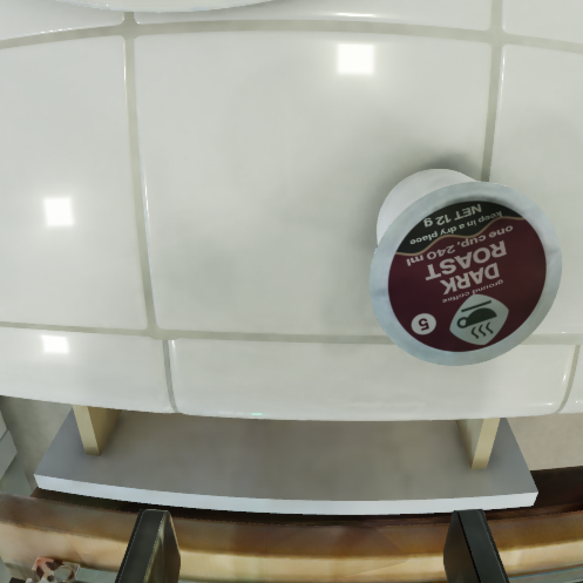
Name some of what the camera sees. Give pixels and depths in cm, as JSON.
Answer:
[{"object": "coffee pod", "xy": [459, 262], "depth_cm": 12.5}]

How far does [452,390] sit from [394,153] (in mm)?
91

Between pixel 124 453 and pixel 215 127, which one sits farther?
pixel 124 453

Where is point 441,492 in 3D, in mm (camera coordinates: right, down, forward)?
(94, 128, 320)

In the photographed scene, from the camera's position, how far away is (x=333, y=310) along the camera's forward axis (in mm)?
185

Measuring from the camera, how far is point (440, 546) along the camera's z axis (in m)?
0.341

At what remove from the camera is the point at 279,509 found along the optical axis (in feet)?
1.058

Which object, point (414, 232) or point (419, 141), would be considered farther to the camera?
point (419, 141)

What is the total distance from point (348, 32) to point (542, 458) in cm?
156.4

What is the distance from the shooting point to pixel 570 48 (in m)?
0.142

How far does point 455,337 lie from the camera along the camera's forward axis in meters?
0.135

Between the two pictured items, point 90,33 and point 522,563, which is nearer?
point 90,33

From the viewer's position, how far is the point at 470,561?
10.8cm

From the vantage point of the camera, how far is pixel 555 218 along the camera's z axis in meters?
0.167

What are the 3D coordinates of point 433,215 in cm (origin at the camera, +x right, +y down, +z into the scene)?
(3.3, -1.7, 12.1)

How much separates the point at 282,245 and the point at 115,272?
2.33 inches

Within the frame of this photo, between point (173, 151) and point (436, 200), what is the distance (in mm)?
86

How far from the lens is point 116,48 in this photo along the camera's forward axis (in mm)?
150
